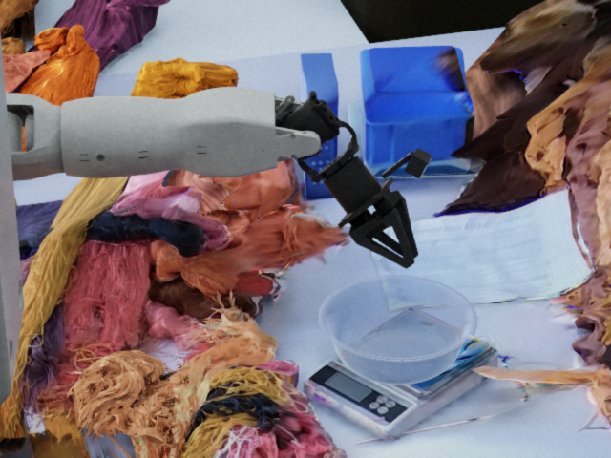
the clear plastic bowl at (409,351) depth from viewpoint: 2.76 m
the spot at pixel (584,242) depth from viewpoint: 3.00 m
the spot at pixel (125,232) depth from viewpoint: 2.86 m
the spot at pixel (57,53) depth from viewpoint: 3.47 m
